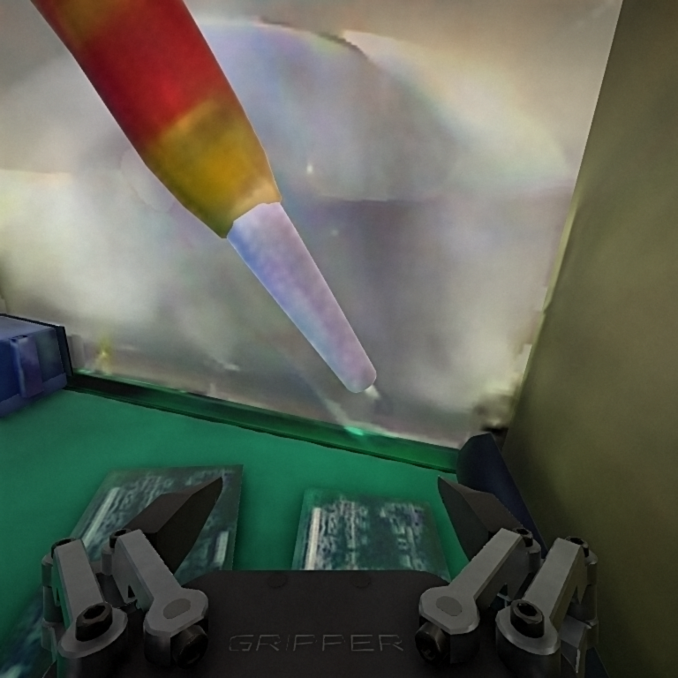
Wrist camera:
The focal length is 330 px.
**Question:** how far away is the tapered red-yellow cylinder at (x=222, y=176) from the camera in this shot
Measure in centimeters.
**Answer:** 18.6 cm

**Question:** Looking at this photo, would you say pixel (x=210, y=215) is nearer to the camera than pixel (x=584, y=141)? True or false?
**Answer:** true

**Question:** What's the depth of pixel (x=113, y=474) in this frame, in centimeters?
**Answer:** 25.4 cm

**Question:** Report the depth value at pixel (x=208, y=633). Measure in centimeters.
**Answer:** 6.6 cm

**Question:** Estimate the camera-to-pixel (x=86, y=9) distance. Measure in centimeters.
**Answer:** 14.6 cm

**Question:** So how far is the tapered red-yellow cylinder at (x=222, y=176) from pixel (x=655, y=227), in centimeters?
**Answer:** 24.2 cm

